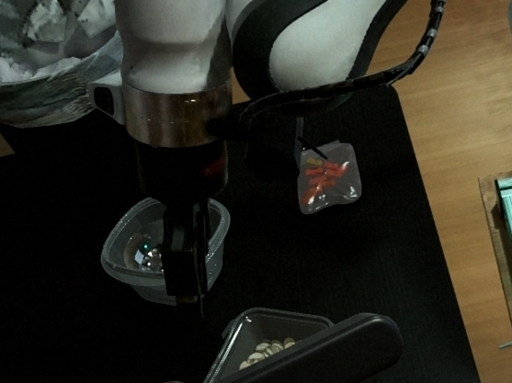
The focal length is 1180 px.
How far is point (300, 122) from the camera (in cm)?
102.7
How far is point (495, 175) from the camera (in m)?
1.631
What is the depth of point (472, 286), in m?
2.548
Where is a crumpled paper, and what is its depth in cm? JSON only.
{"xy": [49, 28], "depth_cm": 175.9}
